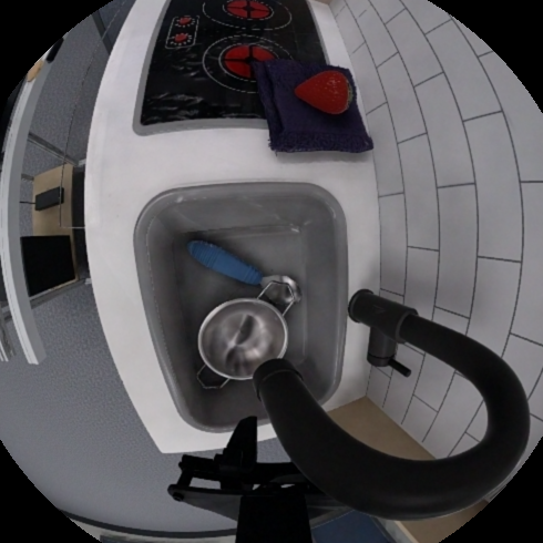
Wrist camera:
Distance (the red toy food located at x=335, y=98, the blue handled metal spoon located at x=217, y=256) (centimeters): 18
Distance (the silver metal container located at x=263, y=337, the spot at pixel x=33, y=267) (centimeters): 64
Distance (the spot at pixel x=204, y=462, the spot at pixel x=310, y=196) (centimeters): 21
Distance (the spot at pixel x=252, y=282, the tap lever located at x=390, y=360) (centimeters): 16
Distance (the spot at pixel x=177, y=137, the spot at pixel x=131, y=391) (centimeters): 23
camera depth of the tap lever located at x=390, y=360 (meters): 0.17
